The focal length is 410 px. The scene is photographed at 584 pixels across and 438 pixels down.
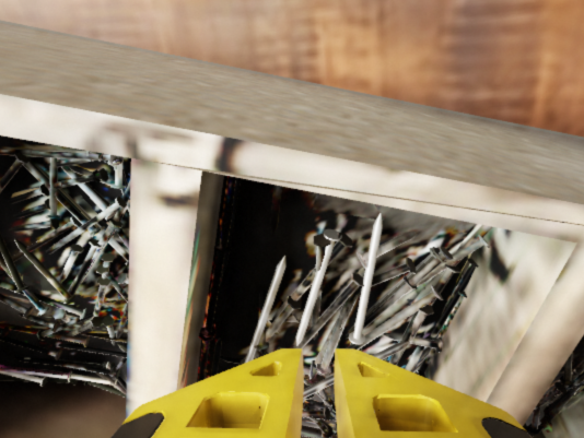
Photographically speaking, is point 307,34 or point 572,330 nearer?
point 572,330

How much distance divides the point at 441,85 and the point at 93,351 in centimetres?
17.3

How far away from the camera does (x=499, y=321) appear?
0.348ft

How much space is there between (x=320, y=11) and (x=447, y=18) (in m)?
0.047

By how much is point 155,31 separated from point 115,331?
117mm

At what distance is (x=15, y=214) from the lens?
0.415 ft

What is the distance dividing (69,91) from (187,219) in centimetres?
3.4

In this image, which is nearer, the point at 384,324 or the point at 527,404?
the point at 527,404

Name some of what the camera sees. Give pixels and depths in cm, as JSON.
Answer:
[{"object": "silver nail", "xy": [315, 289], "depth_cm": 11.5}]

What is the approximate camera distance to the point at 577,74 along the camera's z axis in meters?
0.155

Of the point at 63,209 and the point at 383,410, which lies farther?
the point at 63,209

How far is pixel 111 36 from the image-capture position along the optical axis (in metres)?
0.152

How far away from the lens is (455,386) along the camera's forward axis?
0.400ft

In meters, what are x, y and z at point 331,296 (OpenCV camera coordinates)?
(0.012, 0.024, 0.125)

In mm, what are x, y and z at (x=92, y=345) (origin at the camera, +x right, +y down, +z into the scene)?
(-82, 52, 169)

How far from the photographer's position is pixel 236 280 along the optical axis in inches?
4.84

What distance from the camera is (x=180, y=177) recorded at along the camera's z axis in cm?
7.8

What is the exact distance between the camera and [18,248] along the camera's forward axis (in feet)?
0.421
